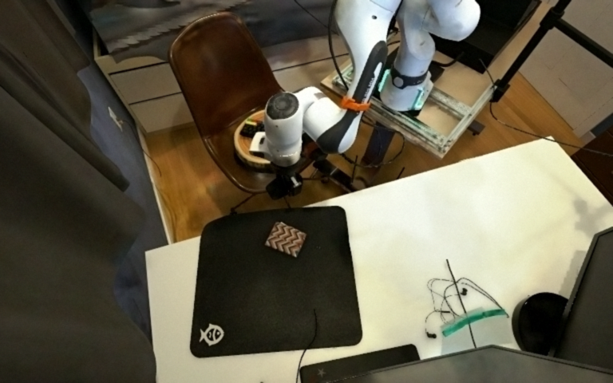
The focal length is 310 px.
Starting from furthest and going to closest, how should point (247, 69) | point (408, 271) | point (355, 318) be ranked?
point (247, 69) → point (408, 271) → point (355, 318)

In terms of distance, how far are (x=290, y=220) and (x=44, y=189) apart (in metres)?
0.605

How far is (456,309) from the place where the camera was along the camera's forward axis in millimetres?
865

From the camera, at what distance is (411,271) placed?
0.911 metres

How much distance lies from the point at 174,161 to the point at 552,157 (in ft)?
6.240

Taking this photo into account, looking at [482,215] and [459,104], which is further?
[459,104]

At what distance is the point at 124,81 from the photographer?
164.8 cm

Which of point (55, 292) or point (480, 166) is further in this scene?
point (480, 166)

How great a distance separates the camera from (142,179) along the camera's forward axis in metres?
1.657

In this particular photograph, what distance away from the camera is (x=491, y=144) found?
2.099m

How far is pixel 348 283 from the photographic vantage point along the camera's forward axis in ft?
2.902

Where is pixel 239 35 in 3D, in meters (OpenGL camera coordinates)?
(-0.284, 0.664, -1.321)

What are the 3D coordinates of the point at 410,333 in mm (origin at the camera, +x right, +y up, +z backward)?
(279, -379, -831)

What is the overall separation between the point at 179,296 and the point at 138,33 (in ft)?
4.198

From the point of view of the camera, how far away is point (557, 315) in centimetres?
83.4

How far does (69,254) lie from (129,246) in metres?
0.173

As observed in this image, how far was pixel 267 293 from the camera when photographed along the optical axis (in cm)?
86.4

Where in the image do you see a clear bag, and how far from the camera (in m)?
[497,327], 0.838 m
